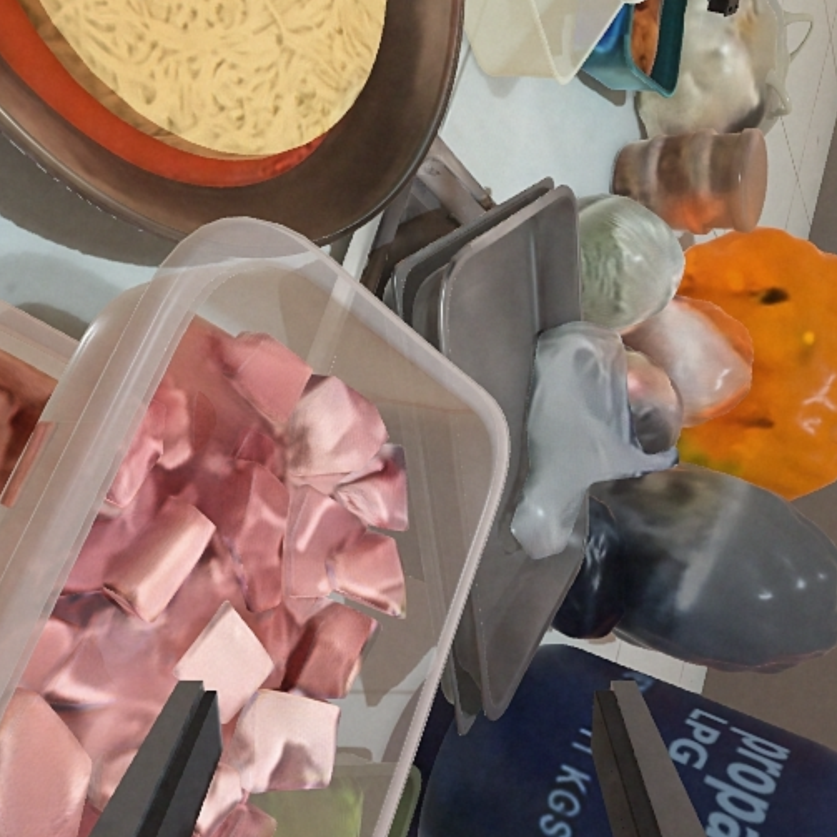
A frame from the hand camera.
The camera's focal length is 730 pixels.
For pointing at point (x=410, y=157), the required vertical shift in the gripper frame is up.
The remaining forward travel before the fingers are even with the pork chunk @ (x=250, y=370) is 9.3 inches.
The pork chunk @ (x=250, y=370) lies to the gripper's left.
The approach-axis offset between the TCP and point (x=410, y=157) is 16.6 inches.
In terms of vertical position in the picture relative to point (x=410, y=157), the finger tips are further down.
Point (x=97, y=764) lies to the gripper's left.
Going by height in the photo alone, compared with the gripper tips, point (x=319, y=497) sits higher.
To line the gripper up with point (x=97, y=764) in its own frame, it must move 5.9 inches down.
